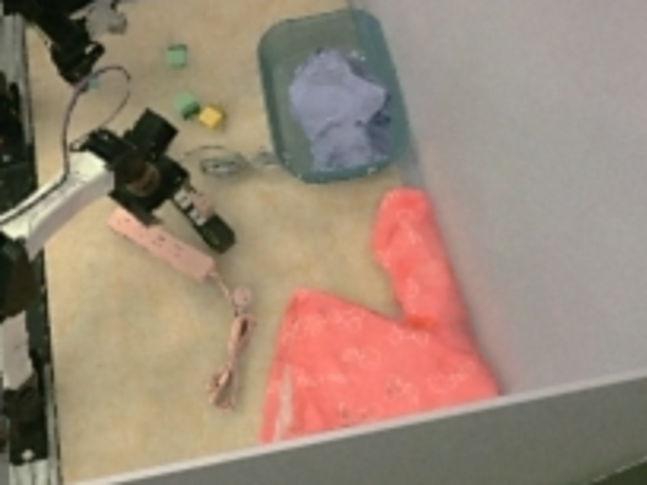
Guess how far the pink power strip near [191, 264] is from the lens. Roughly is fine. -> About 140 centimetres.
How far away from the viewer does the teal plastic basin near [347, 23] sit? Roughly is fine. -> About 156 centimetres.
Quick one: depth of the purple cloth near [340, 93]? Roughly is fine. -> About 149 centimetres.
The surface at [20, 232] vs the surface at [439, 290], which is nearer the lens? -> The surface at [20, 232].
